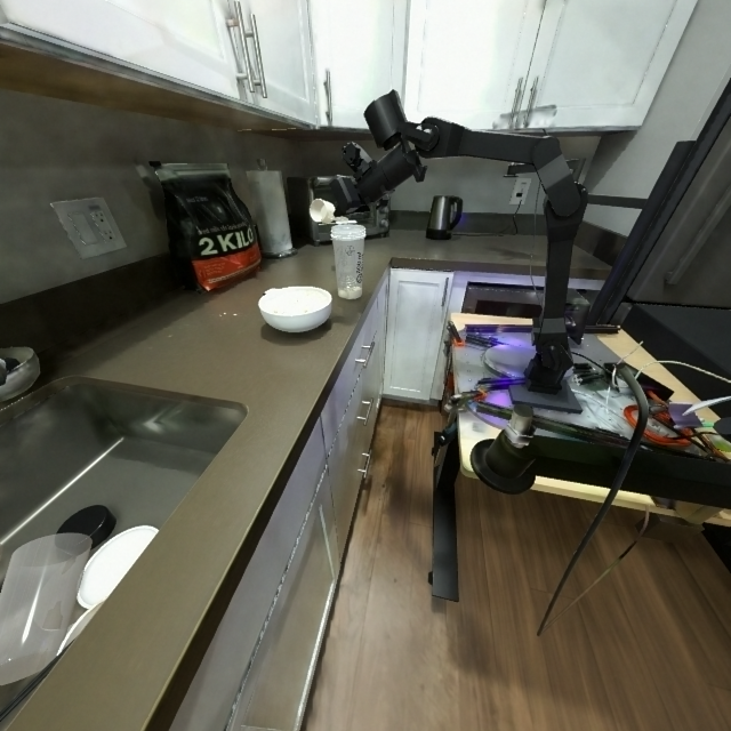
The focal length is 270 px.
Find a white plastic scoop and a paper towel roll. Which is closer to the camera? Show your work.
White plastic scoop: pixel (321, 211), depth ≈ 68.8 cm
Paper towel roll: pixel (276, 227), depth ≈ 110.4 cm
Depths: 68.8 < 110.4
Closer to the camera: white plastic scoop
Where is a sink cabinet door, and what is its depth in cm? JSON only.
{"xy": [295, 648], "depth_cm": 56.7}
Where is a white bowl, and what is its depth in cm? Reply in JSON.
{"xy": [292, 320], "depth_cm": 57.2}
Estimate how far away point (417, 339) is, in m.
1.399
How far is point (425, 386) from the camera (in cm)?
155.4
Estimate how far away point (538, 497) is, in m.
1.275
